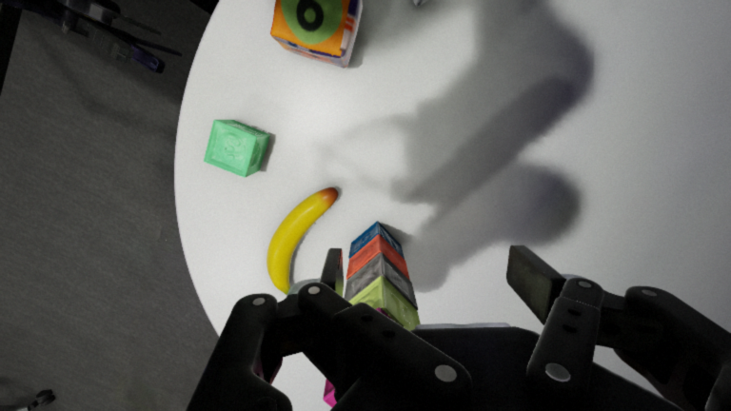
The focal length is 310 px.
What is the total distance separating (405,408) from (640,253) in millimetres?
554

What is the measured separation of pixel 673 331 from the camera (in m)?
0.09

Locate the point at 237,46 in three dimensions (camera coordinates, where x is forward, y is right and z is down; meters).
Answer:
(0.390, -0.161, -0.201)

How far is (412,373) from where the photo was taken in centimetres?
7.2

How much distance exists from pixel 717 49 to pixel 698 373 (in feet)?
1.67

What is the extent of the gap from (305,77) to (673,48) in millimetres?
460

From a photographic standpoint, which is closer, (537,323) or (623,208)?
(623,208)

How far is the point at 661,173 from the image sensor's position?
42.5 centimetres

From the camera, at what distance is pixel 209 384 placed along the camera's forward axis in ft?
0.24

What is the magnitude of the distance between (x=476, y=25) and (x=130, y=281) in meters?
1.55

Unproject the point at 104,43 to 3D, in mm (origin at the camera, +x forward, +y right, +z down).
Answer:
(353, -298, -185)

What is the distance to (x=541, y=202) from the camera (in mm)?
438

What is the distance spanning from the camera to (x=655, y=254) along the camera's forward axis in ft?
1.50

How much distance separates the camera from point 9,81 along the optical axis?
1.10 meters

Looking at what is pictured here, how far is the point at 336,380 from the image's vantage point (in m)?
0.10

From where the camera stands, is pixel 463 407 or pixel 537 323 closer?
pixel 463 407

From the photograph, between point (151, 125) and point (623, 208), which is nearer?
point (623, 208)

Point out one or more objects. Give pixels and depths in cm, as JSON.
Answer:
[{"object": "gray cube", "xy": [367, 278], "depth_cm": 32.0}, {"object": "green block", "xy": [243, 153], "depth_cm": 37.6}, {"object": "orange cube", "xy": [376, 248], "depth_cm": 36.5}, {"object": "yellow banana", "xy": [285, 243], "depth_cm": 42.3}]
